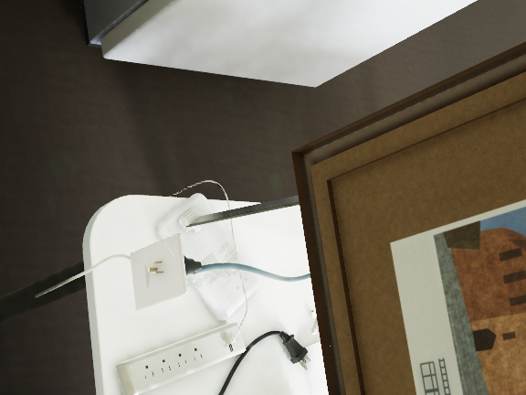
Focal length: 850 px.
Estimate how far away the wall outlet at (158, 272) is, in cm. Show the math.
Actual size ≈ 7.5 cm
Opposite edges: (154, 242), (162, 302)
Size in pixels = √((162 − 154)² + (302 − 242)²) = 61 px
Distance = focal length × actual size ÷ size in pixels = 850 × 7.5 ÷ 61 = 104.5 cm
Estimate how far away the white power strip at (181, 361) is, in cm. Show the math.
Actual size ≈ 4.9 cm
Opposite edges: (174, 343), (186, 374)
Size in pixels = √((186 − 174)² + (374 − 343)²) = 33 px
Distance = focal length × actual size ÷ size in pixels = 850 × 4.9 ÷ 33 = 126.2 cm
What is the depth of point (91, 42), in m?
2.129
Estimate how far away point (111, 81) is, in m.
2.210
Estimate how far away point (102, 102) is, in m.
2.174
